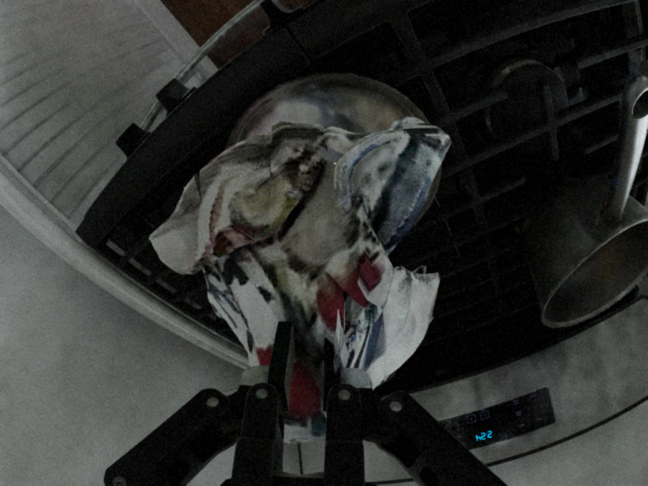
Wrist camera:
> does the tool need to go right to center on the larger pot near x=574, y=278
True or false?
true
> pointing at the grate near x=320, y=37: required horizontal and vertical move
right by 5 mm, up by 155 mm
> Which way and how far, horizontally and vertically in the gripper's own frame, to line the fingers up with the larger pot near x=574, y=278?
right by 367 mm, down by 88 mm
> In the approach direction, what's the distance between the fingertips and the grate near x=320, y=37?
119 mm
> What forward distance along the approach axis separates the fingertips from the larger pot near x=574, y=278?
161 mm
